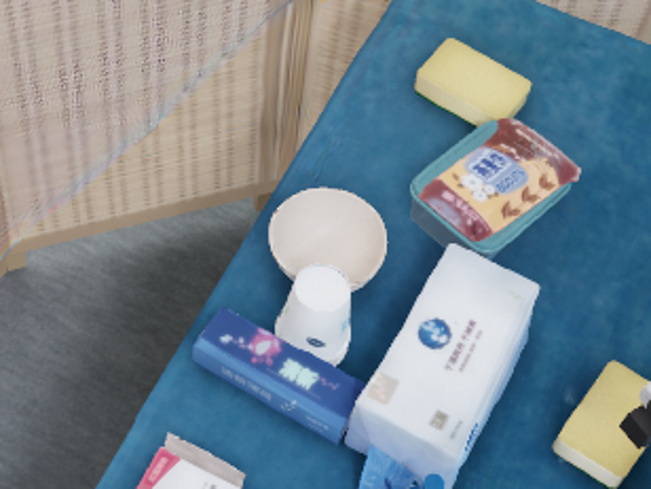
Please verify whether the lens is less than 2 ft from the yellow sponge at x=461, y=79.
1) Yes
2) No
2
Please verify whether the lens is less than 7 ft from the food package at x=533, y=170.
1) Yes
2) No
1
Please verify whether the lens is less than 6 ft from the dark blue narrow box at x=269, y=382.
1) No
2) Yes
2
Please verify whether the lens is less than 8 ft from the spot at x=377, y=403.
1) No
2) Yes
2
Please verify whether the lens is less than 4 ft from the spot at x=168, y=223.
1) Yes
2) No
2
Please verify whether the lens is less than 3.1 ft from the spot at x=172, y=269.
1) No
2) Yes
1
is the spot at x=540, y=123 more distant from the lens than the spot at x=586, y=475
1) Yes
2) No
1
